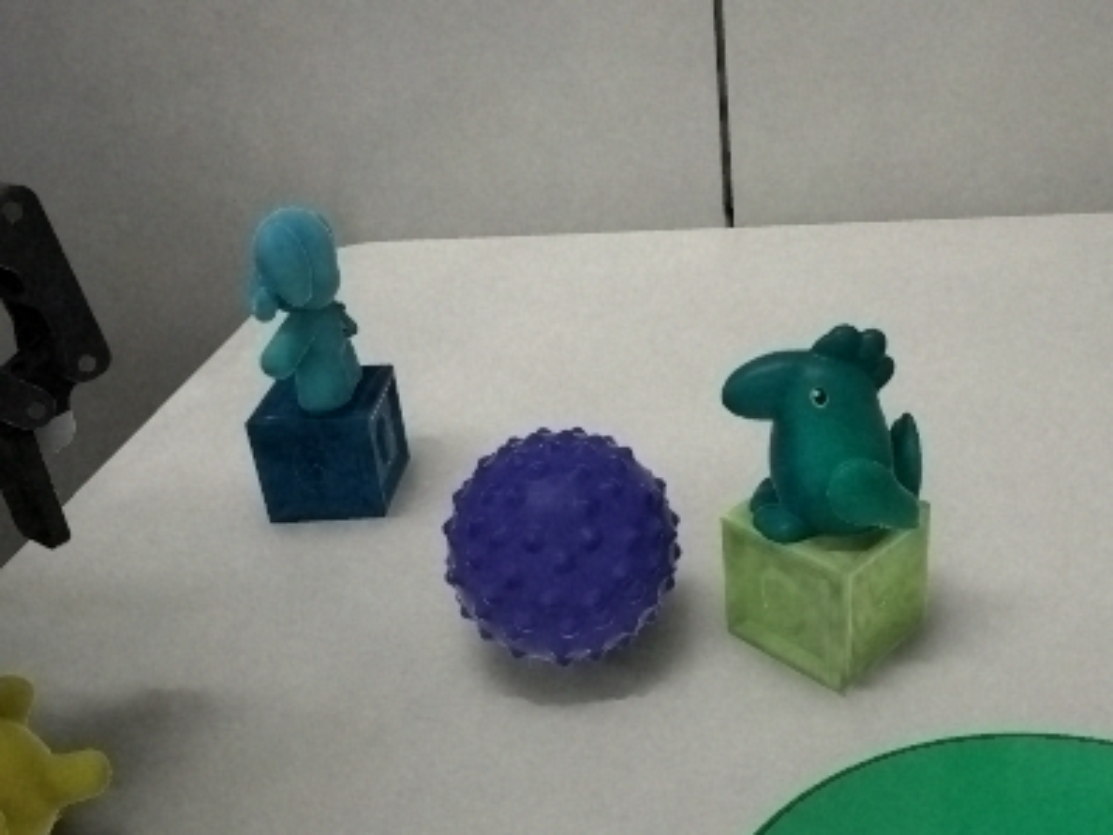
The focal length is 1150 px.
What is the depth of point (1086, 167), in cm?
81.5
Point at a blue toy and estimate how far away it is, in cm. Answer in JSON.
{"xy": [319, 335], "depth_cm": 49.9}
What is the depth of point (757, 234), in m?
0.84
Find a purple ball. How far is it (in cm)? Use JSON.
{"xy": [543, 524], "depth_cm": 38.4}
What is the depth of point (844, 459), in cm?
37.5
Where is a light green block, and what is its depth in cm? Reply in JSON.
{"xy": [869, 611], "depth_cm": 40.5}
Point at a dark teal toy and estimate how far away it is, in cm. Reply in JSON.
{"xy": [827, 465], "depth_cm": 37.6}
